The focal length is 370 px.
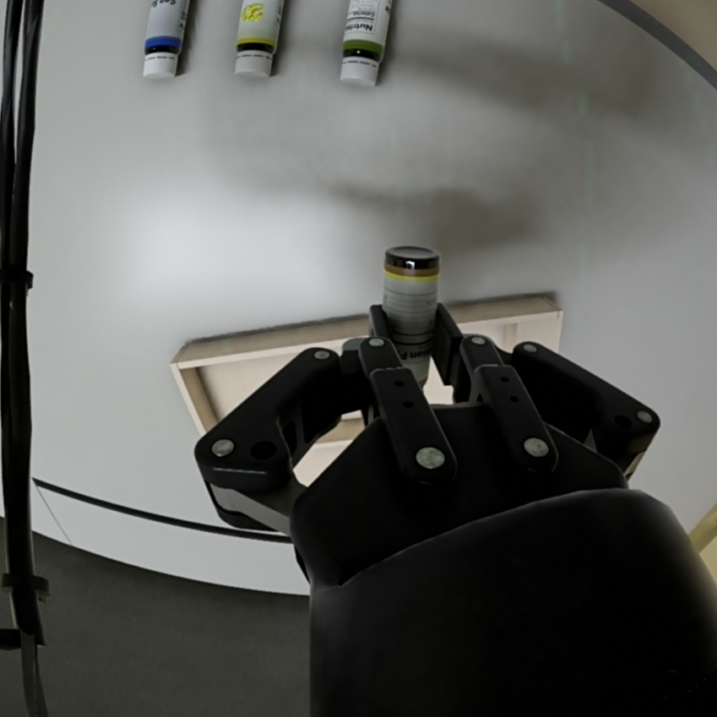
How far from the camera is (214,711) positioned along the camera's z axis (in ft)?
1.04

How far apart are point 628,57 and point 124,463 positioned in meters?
0.58

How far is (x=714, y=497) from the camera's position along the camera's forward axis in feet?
1.62

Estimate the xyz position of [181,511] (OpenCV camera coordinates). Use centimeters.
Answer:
(-19.9, 17.4, 36.3)

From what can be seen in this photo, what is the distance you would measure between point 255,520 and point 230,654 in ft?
1.75

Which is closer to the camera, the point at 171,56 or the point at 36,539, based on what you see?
the point at 171,56

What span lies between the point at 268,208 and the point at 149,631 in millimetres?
605

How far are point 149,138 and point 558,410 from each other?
0.27 metres

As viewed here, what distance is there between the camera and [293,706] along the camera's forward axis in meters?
0.35

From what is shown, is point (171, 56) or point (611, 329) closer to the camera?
point (171, 56)

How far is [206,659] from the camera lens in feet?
1.27

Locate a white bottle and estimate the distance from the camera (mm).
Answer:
(176, 3), 125 mm

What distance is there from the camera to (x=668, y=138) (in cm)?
18.7

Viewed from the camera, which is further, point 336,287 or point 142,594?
point 142,594

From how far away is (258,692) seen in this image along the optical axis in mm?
360

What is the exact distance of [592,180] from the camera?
0.21 meters

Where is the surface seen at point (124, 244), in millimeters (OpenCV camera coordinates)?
(-165, -80, 218)

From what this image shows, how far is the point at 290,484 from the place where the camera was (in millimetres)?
83
